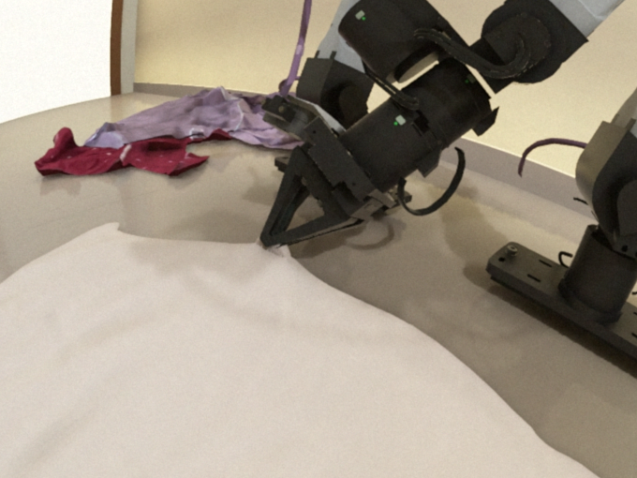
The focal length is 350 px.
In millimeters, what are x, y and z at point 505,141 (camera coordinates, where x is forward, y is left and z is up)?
(593, -361, 196)

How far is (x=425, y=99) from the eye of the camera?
218 mm

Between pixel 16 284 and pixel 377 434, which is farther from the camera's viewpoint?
pixel 16 284

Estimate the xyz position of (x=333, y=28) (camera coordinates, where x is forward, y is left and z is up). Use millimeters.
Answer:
(351, -10, 243)

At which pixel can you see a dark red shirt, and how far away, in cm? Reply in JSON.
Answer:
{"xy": [166, 150], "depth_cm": 62.0}

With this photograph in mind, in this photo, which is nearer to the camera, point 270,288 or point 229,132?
point 270,288

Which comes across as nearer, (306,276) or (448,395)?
(448,395)

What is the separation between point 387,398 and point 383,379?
1.5 cm

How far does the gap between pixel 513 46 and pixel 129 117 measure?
0.87m

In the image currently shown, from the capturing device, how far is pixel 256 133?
69.6cm

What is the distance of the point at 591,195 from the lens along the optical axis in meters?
0.18

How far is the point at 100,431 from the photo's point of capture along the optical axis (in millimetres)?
140

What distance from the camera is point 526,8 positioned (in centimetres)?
15.6

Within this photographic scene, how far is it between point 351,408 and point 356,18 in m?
0.26

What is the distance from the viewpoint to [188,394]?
17.3cm

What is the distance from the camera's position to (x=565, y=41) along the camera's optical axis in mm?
153

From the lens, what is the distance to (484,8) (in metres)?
0.52

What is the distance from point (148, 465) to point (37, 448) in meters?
0.07
